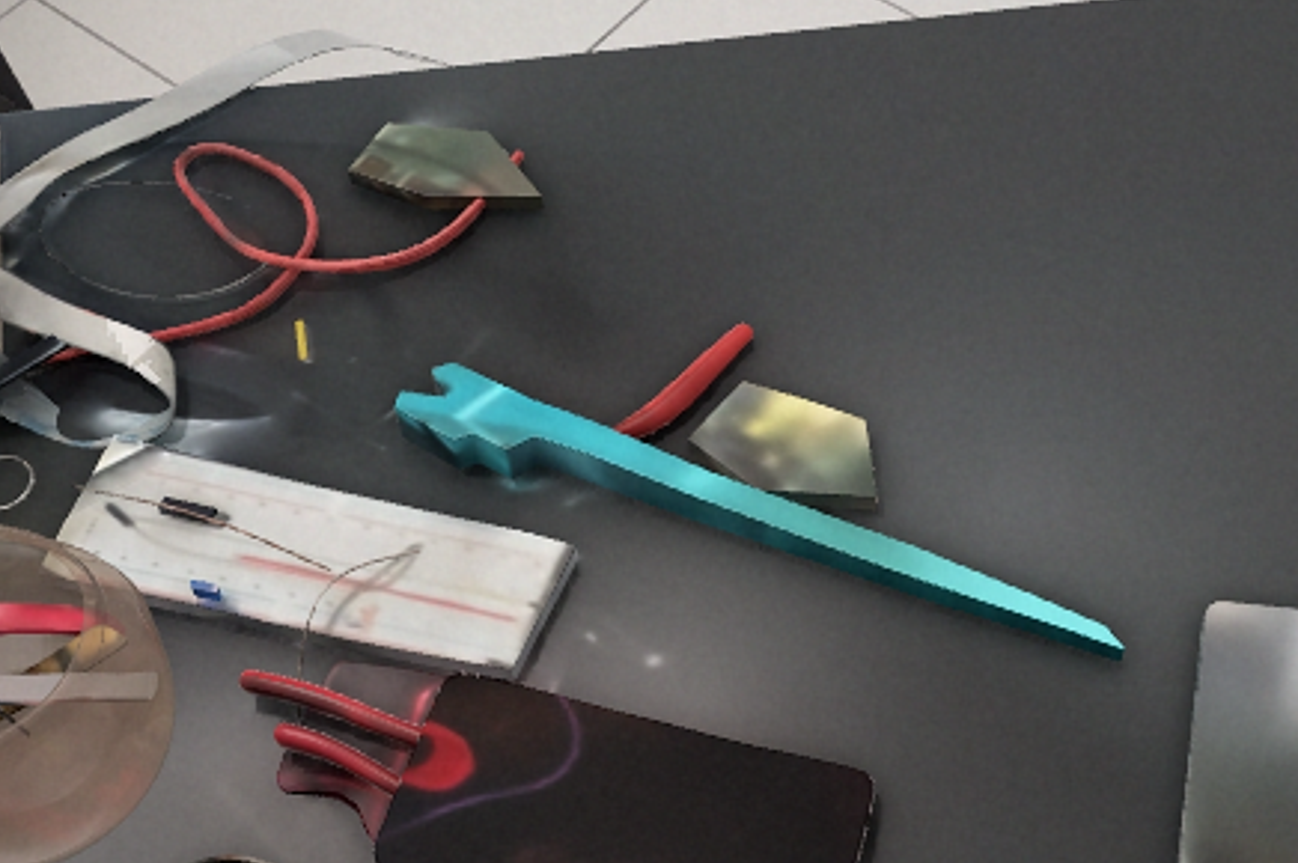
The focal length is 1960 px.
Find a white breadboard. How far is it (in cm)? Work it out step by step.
Position in the image: (180, 504)
Edges: (64, 523), (538, 636)
Apparent span = √((538 − 64)² + (636 − 523)²) = 487 px
Physical span ≈ 17.6 cm
Distance from the camera = focal length × physical span ÷ apparent span = 1960 × 17.6 ÷ 487 = 70.8 cm
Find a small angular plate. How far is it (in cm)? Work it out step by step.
Position in the image: (436, 171)
Edges: (348, 166), (518, 166)
Apparent span = 518 − 348 = 170 px
Physical span ≈ 6.8 cm
Distance from the camera = focal length × physical span ÷ apparent span = 1960 × 6.8 ÷ 170 = 78.4 cm
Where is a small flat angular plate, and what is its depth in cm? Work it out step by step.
Position in the image: (745, 444)
Edges: (705, 420), (875, 476)
Apparent span = √((875 − 705)² + (476 − 420)²) = 179 px
Physical span ≈ 6.5 cm
Distance from the camera = focal length × physical span ÷ apparent span = 1960 × 6.5 ÷ 179 = 71.2 cm
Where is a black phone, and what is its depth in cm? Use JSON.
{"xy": [724, 855], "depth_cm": 61.2}
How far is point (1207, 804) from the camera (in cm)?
62.4
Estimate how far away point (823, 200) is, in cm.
77.9
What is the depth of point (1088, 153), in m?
0.791
